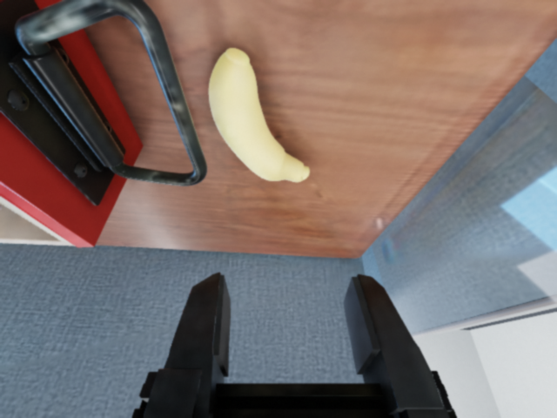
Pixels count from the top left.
The distance between the lens and the yellow banana at (x=231, y=90) is 5 inches.
Measured from the camera, the spot at (x=130, y=3) is 3 inches away.
Along the camera's viewing axis, the spot at (x=412, y=126) is 7 inches out.
The distance of the yellow banana at (x=231, y=90) from the spot at (x=172, y=404) is about 5 inches.
